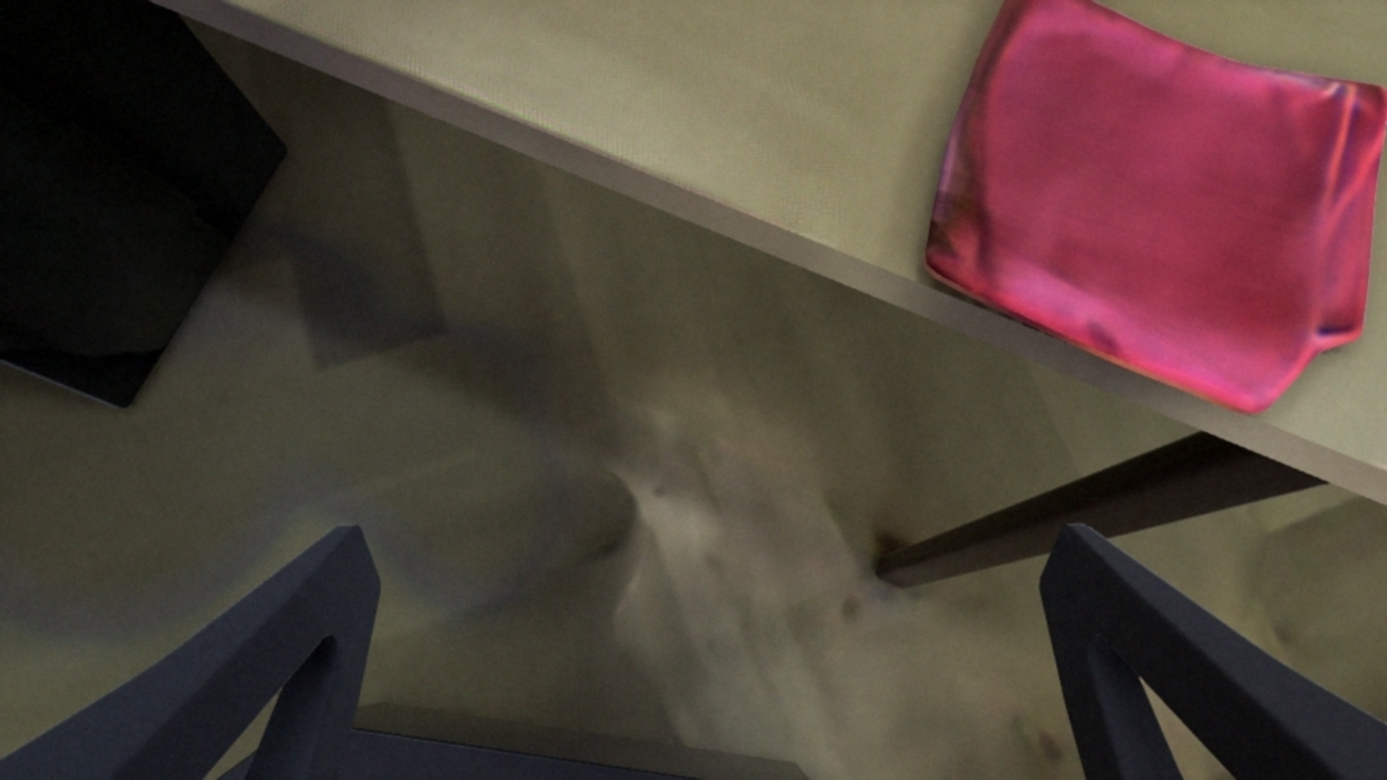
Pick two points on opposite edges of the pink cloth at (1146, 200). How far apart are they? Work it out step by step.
Actual size ~ 16.5 cm
Endpoints: (947, 142), (1370, 267)
Size in the image = sqrt((1370 - 947)**2 + (267 - 142)**2) = 441 px
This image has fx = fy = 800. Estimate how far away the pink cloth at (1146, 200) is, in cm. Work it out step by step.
Depth = focal length * actual size / size in the image = 800 * 16.5 / 441 = 29.9 cm
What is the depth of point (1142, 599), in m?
0.094
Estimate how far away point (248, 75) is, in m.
1.232
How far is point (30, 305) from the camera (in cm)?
88.1
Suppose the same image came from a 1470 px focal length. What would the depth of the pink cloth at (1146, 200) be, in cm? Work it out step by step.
Depth = focal length * actual size / size in the image = 1470 * 16.5 / 441 = 55.0 cm
